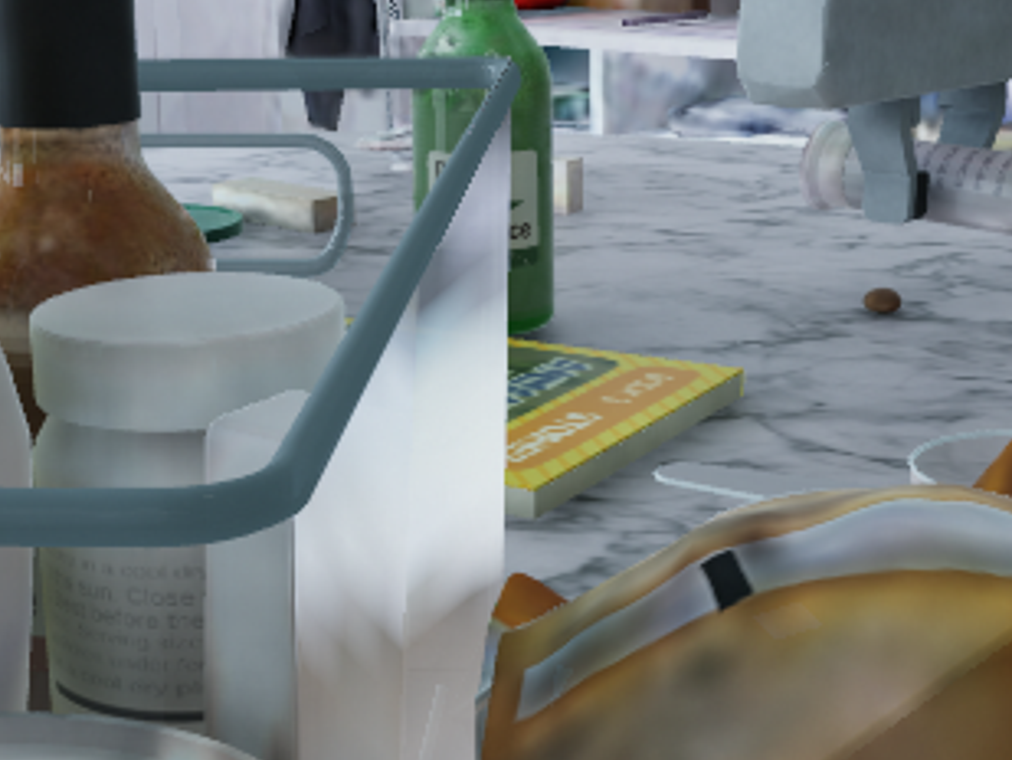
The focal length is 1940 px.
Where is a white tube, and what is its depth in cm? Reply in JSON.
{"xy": [987, 175], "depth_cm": 66.9}
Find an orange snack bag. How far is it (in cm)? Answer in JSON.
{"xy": [820, 689], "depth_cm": 24.1}
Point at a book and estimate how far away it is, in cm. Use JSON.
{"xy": [620, 411], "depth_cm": 54.9}
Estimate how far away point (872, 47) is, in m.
0.622
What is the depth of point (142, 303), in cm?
29.2
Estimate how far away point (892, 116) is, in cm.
65.9
